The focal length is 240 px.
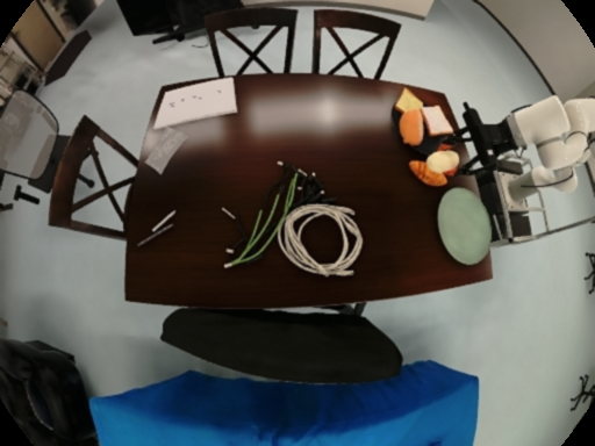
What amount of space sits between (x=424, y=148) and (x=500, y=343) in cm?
184.1

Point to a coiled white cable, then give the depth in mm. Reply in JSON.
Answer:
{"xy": [301, 210], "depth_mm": 598}

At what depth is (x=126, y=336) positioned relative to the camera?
1.17 m

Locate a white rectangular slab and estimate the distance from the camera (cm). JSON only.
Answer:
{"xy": [196, 95], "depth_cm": 71.5}

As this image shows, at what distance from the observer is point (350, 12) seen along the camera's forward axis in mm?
721

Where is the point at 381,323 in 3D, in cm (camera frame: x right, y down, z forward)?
(51.2, 61.1, 129.7)

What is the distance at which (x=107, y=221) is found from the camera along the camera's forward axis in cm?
133.5

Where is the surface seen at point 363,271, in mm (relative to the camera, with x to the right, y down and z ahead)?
(177, 130, 615)

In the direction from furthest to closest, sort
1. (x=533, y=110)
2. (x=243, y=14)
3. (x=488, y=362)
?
(x=488, y=362) > (x=243, y=14) > (x=533, y=110)

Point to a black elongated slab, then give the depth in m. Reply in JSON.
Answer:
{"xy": [246, 352], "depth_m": 0.449}

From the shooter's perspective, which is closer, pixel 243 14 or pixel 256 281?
pixel 256 281

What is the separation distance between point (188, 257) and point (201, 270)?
2.02 inches

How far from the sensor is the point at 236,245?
1.987 feet

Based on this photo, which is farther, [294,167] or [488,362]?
[488,362]

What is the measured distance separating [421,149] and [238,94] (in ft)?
2.16

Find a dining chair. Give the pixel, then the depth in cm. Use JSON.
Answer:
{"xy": [266, 16], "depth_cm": 73.2}

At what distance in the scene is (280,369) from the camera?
17.11 inches

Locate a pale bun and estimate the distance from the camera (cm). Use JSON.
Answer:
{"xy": [441, 162], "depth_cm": 57.2}

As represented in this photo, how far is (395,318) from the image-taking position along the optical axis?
4.287ft

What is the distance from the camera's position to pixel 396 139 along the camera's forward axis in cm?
72.3

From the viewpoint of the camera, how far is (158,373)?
1128 millimetres

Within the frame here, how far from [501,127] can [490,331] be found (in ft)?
5.79
